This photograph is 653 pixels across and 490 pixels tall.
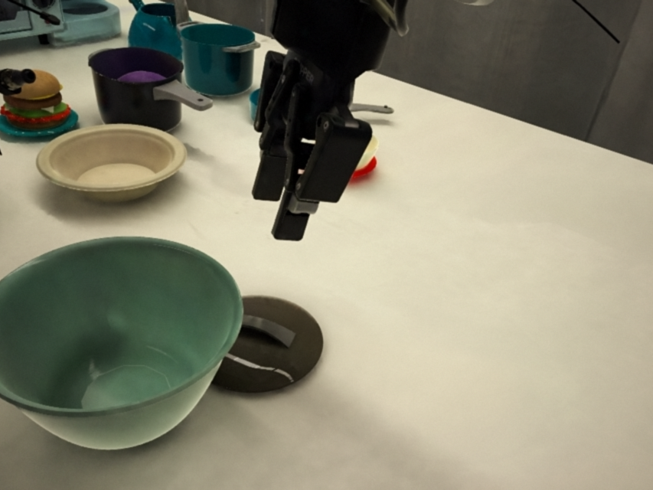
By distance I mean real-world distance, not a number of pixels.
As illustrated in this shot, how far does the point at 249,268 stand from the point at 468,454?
0.270 meters

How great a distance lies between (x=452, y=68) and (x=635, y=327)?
2.672ft

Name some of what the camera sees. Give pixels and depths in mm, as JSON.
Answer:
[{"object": "teal pot", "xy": [223, 68], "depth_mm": 905}, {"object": "mint green bowl", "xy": [82, 371], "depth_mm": 459}, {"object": "beige bowl", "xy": [126, 174], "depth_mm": 718}]

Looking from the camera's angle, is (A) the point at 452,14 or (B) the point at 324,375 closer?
(B) the point at 324,375

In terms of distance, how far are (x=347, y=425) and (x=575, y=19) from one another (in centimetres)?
90.5

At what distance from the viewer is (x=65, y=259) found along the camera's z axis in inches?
17.54

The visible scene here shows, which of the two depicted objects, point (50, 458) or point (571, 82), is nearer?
point (50, 458)

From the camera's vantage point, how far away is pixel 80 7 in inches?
44.19

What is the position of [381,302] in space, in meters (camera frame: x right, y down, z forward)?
(0.051, 0.053, 0.562)

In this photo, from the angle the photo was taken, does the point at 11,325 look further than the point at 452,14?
No

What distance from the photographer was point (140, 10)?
1.035 meters

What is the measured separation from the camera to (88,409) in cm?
33.2

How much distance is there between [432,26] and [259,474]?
3.566ft

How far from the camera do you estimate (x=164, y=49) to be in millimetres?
1034

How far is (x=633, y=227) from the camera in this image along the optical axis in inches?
27.84

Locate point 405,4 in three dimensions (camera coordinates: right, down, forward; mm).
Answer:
(32, -98, 247)

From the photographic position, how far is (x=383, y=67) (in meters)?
1.332

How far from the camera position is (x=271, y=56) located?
1.423ft
